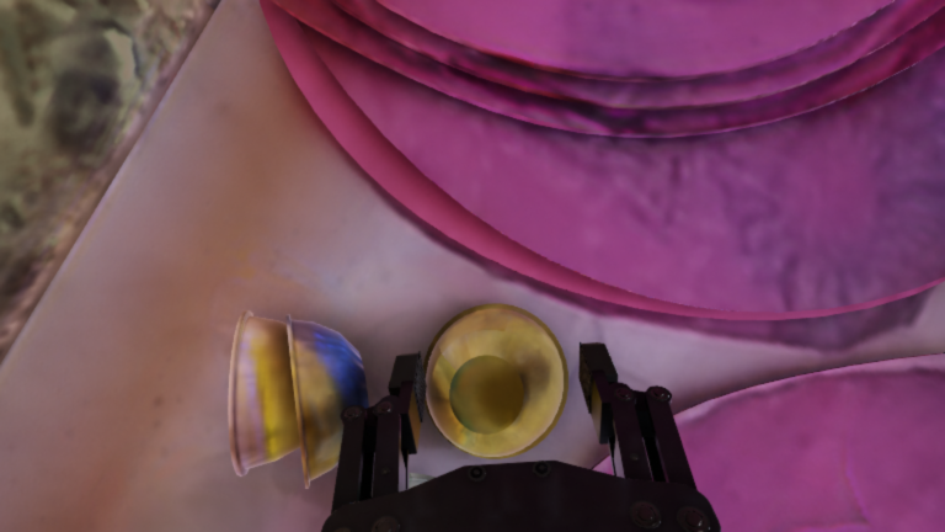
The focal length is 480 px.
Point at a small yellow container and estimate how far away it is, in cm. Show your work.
Position in the image: (521, 394)
Endpoints: (495, 302), (495, 459)
Size in the image = 459 − 302 = 157 px
True size ≈ 6.1 cm
Depth = focal length × true size / size in the image = 480 × 6.1 / 157 = 18.6 cm
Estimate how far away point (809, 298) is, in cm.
18.6
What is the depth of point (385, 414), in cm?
14.7
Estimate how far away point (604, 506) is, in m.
0.112
